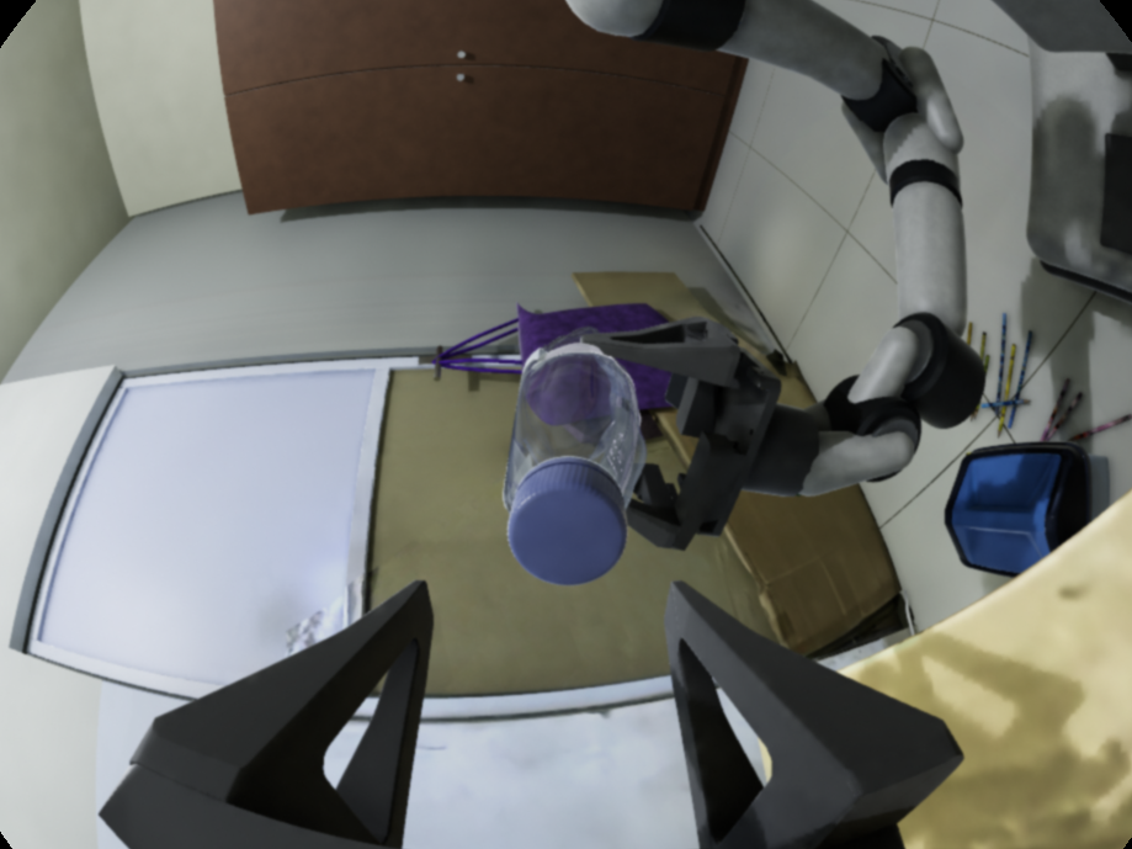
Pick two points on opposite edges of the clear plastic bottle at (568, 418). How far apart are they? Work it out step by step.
Actual span ≈ 4.4 cm
Opposite edges: (513, 422), (640, 415)
Span in pixels = sqrt((640 - 513)^2 + (422 - 415)^2) = 127 px
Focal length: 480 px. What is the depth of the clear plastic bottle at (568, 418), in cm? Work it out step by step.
Distance from the camera = focal length * actual span / span in pixels = 480 * 4.4 / 127 = 16.6 cm
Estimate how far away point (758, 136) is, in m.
1.27
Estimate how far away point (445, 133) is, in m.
1.34
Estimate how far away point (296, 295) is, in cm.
125.9
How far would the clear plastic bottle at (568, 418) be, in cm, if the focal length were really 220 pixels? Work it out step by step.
Distance from the camera = focal length * actual span / span in pixels = 220 * 4.4 / 127 = 7.6 cm
